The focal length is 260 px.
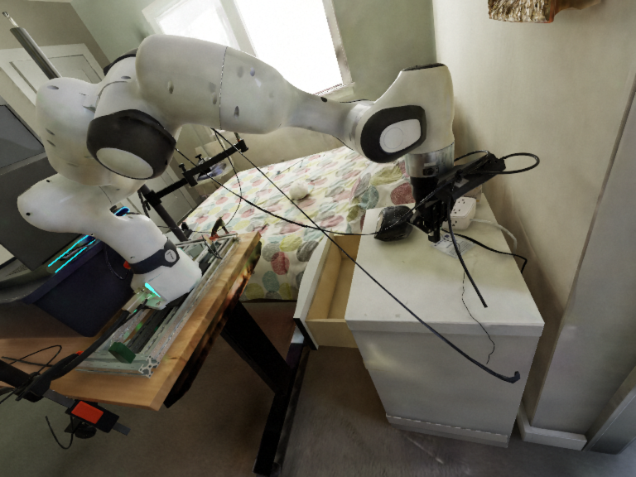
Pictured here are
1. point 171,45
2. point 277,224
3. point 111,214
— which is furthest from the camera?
point 277,224

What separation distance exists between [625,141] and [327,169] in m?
1.753

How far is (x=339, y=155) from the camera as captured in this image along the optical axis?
213.4 cm

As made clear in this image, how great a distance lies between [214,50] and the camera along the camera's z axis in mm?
329

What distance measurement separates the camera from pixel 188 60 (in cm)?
31.7

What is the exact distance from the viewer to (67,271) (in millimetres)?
709

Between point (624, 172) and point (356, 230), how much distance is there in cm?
88.4

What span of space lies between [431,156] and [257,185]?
6.539 feet

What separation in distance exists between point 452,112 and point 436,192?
13.3cm

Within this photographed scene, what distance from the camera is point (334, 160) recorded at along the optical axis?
2.080 m

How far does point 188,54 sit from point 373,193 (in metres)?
0.855

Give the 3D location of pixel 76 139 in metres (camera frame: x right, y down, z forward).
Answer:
(-0.376, -0.154, 0.400)

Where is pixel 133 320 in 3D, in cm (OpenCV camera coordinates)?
(-54.8, 24.2, 76.4)

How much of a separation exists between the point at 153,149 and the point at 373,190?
33.64 inches

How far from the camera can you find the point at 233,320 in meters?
0.814

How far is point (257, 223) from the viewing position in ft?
5.442

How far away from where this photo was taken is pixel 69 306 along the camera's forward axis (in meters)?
0.712

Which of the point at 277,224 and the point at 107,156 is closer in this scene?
the point at 107,156

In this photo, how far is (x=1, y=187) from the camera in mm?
666

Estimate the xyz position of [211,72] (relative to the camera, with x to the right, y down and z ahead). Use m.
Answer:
(-0.134, -0.209, 0.324)

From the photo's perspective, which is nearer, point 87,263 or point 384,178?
point 87,263

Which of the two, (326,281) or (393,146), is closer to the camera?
(393,146)

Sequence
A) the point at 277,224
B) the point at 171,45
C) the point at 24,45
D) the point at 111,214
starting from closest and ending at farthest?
the point at 171,45 < the point at 111,214 < the point at 24,45 < the point at 277,224
